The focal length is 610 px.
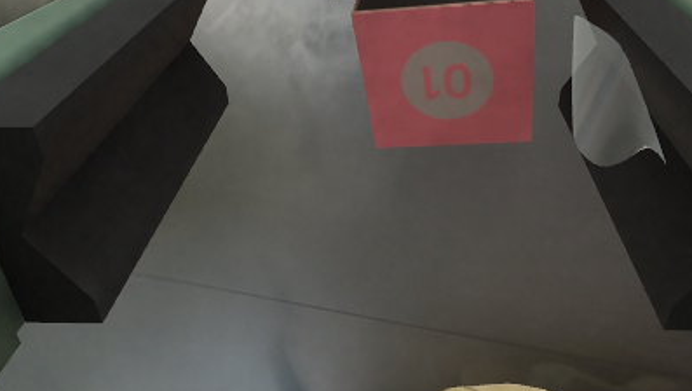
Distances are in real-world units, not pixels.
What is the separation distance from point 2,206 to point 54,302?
1.1cm

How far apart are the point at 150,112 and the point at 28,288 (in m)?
0.03

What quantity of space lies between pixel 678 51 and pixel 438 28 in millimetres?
28

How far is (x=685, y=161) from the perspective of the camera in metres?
0.06

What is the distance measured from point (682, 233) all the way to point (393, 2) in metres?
0.04

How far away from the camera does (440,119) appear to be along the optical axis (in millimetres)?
84

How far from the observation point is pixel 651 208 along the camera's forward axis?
0.06 metres

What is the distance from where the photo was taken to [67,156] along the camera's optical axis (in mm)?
58

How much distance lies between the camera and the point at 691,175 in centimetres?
6.0

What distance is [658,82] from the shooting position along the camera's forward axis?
0.190 ft

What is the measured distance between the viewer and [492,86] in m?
0.08

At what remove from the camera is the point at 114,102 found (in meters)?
0.07

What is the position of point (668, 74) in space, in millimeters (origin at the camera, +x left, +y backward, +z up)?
(-31, -55, 11)

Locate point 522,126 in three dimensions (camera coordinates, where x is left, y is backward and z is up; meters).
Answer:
(-0.024, -0.082, 0.009)

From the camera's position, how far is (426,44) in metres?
0.08

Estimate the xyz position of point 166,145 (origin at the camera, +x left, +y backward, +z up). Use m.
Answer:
(0.023, -0.080, 0.006)
